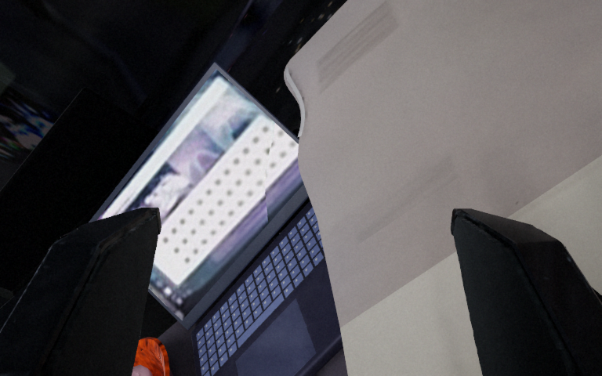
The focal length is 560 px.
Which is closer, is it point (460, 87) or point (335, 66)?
point (460, 87)

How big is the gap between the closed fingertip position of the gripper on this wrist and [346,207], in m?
0.34

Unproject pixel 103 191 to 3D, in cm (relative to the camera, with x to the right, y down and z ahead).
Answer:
(-40.1, 0.7, 113.2)

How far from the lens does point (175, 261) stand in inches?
32.55

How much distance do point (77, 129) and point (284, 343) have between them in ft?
2.00

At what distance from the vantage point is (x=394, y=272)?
0.38m

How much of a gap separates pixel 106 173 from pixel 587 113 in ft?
3.11

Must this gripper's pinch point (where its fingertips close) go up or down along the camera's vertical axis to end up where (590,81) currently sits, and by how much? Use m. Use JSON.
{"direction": "up", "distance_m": 0.071}

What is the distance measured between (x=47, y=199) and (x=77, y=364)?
1.18 meters

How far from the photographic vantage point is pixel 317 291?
662mm

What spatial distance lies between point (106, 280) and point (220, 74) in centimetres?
72.1

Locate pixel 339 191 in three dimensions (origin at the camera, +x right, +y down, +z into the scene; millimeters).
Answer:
(32, 3, 477)

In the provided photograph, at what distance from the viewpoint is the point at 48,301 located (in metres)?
0.07

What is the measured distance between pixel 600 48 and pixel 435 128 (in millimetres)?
122

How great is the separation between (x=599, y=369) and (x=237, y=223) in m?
0.75

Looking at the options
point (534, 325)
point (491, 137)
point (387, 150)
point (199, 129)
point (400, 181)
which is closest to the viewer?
point (534, 325)

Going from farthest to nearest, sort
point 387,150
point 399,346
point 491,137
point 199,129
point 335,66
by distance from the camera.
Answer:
point 199,129, point 335,66, point 387,150, point 491,137, point 399,346

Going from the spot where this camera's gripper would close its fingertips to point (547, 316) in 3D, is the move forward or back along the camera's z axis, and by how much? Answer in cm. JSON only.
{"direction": "back", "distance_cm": 4.4}

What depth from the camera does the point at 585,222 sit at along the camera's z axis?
29.3cm

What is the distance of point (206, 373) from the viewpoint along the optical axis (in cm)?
74.8

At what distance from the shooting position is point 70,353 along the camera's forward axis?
6.8cm

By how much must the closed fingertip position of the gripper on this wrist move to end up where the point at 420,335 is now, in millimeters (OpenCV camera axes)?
(71, 83, 222)

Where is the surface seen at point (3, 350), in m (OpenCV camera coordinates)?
(-0.034, 0.019, 0.064)

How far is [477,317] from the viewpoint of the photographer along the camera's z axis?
97 mm

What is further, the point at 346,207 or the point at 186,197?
the point at 186,197

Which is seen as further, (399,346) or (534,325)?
(399,346)

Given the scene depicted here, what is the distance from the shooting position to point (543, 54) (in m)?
0.38
